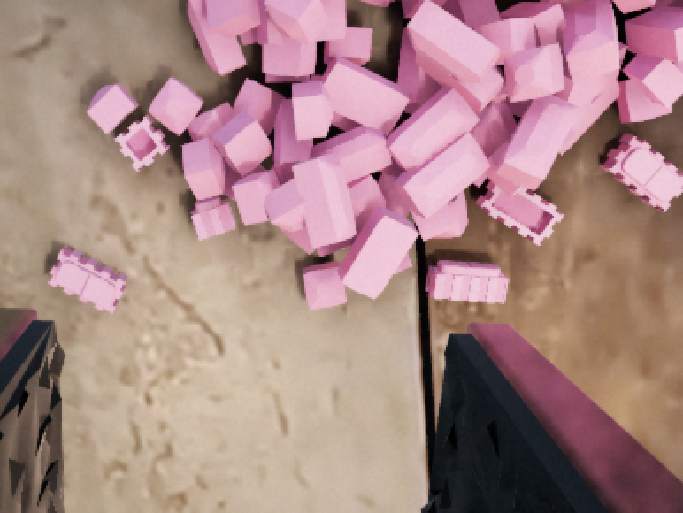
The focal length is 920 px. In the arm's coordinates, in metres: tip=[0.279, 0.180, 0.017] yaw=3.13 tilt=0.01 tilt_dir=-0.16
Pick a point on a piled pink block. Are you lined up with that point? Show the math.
Piled pink block: at (531, 168)
Spot straight below the gripper: (255, 230)
Error right in the image ≈ 0.048 m
Error up in the image ≈ 0.018 m
Image right, in the arm's axes = (cos(yaw), sin(yaw)) = (cos(3.13), sin(3.13)) = (-1.000, 0.012)
Image up, in the arm's axes = (-sin(yaw), cos(yaw)) = (-0.012, -1.000)
Move = error right × image right + error up × image up = 0.048 × (-1.000, 0.012) + 0.018 × (-0.012, -1.000) = (-0.048, -0.017) m
Target = tip + move = (0.279, 0.180) + (-0.048, -0.017) = (0.231, 0.163) m
Length of the move = √((-0.048)² + (-0.017)²) = 0.051 m
Lined up (within 0.02 m)? 0.051 ≥ 0.02, so no
